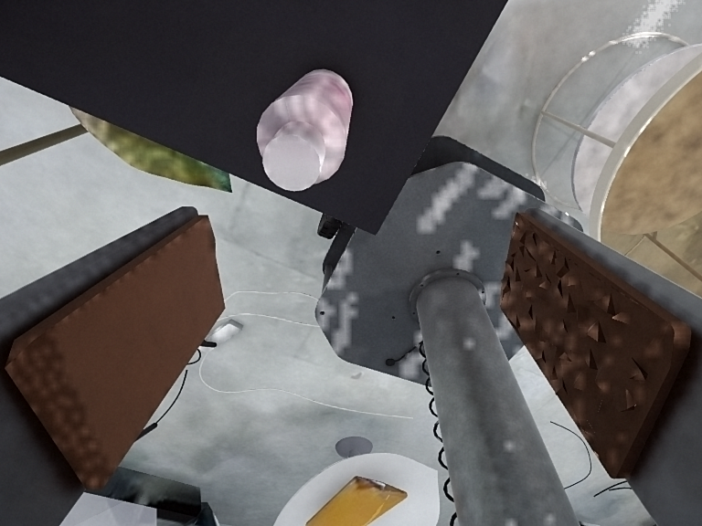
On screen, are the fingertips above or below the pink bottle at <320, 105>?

below

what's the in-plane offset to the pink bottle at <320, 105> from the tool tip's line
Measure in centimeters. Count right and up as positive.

[-1.9, 3.4]

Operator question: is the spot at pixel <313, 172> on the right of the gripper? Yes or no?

no

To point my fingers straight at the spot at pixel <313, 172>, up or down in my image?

up

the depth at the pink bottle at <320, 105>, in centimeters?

15.5

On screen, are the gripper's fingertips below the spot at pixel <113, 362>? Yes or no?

no

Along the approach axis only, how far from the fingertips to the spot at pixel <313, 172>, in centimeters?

6.4

